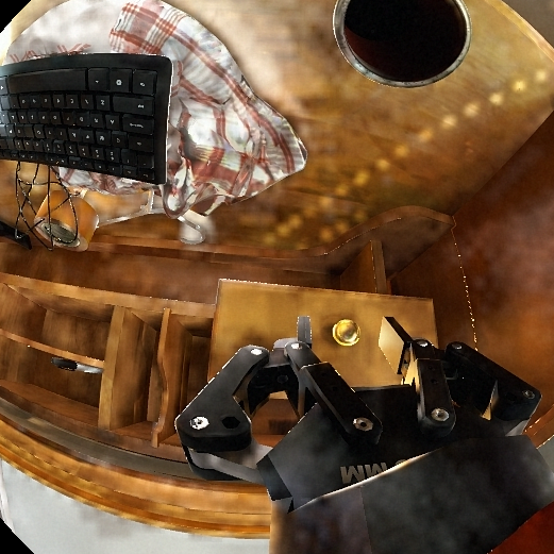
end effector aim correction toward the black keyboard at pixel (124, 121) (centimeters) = 17.8 to the left / 16.1 up
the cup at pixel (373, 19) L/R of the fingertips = right
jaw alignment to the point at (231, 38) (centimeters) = 8.4 to the left / 22.4 up
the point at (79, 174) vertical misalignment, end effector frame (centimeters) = 13.7 up
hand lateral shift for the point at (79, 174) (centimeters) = 29.5 to the left
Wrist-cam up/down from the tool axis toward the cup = up
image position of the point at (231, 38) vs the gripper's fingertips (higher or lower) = higher
